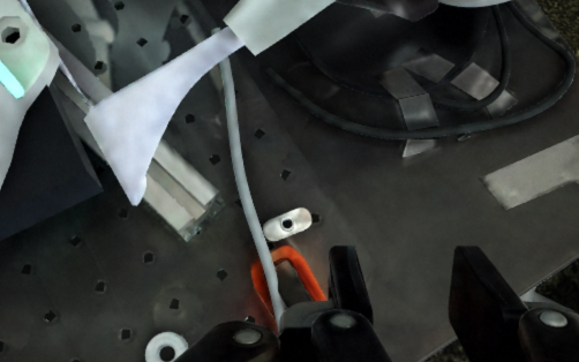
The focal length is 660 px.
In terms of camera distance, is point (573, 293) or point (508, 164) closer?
point (508, 164)

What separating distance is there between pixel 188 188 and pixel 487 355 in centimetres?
17.5

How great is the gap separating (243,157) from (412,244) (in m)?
0.09

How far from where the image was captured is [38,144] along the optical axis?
272 millimetres

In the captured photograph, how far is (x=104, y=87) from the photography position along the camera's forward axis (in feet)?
1.00

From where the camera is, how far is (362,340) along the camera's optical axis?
11.8 cm

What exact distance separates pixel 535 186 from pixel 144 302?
0.20 metres

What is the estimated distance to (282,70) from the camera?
0.35 metres

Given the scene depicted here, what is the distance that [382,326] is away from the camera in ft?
1.01

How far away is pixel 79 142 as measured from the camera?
294mm

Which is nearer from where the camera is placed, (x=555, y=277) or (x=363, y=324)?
(x=363, y=324)

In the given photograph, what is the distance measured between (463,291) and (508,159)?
0.19 metres

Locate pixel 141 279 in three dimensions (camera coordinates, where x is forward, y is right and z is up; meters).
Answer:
(0.303, -0.069, -0.046)

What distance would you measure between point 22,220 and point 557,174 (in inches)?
10.07

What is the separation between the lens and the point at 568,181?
33.0 centimetres

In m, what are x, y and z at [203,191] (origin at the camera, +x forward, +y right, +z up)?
(0.290, -0.038, -0.005)

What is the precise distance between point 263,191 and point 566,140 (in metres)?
0.16

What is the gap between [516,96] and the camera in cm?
34.5

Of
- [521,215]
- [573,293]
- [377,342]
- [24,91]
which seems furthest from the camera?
[573,293]

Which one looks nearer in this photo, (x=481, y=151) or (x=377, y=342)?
(x=377, y=342)

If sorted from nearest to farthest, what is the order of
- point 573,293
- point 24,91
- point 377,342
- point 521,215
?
point 377,342
point 24,91
point 521,215
point 573,293

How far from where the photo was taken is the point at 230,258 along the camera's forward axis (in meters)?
0.31

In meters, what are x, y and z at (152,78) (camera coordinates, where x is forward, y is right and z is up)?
(0.185, -0.039, 0.029)
